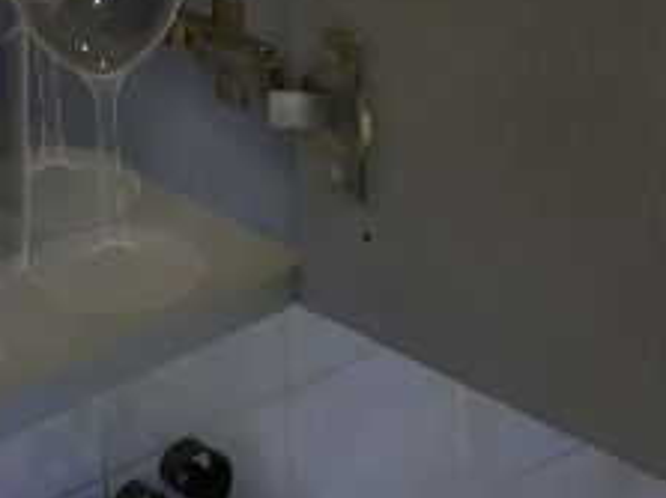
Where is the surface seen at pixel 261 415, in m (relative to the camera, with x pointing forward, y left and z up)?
(2.207, 0.034, -0.079)

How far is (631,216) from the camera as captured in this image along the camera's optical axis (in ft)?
5.244

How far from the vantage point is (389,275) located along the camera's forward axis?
5.612 feet

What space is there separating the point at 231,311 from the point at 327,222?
0.162 feet

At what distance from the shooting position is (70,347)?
170.2cm

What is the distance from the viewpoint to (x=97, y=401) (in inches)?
83.77

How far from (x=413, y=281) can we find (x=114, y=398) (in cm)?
45.6

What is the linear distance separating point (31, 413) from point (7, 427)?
0.037 feet

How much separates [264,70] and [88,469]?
1.528ft

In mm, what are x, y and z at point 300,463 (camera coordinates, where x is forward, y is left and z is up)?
(2237, 16, -103)

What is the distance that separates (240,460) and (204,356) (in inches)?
2.62

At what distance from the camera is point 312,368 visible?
7.284 feet

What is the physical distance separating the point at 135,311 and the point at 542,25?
0.216 m

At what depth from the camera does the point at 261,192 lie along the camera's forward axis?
5.790ft

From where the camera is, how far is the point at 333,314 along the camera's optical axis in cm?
174.5

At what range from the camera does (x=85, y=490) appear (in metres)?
2.142

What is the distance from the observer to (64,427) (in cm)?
211.9

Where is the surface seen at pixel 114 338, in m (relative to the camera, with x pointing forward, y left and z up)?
(1.706, 0.080, -0.033)
